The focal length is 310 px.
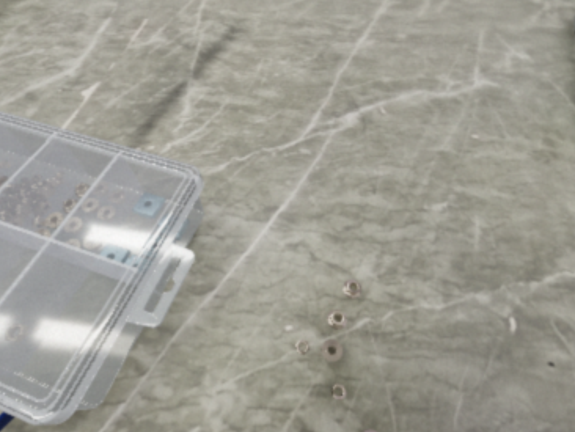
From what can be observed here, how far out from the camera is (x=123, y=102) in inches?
10.74

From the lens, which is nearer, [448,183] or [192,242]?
[192,242]

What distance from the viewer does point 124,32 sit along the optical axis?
0.330 meters

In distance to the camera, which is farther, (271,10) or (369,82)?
(271,10)

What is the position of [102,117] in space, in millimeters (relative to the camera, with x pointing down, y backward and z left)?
(-83, -263, 159)

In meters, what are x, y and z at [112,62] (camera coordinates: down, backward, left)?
(-0.148, -0.303, 0.172)

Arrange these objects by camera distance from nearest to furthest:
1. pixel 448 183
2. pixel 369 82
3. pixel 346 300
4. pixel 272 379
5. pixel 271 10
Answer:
pixel 272 379
pixel 346 300
pixel 448 183
pixel 369 82
pixel 271 10

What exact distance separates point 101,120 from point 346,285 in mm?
240

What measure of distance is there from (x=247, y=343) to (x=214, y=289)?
0.038 metres

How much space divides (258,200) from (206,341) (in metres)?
0.100

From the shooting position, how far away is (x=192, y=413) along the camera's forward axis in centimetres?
15.3

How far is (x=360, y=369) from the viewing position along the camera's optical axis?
167 millimetres

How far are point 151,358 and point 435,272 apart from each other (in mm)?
176

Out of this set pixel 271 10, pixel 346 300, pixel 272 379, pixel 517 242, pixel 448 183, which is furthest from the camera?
pixel 271 10

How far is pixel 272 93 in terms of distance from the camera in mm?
286

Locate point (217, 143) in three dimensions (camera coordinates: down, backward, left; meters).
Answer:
(-0.057, -0.251, 0.058)

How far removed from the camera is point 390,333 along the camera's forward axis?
0.585 ft

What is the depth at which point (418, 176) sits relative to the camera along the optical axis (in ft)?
0.791

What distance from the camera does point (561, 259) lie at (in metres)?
0.209

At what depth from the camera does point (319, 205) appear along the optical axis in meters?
0.224

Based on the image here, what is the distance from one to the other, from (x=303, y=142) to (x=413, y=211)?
0.100 meters

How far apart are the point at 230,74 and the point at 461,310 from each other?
0.270 m

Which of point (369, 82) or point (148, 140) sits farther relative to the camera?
point (369, 82)
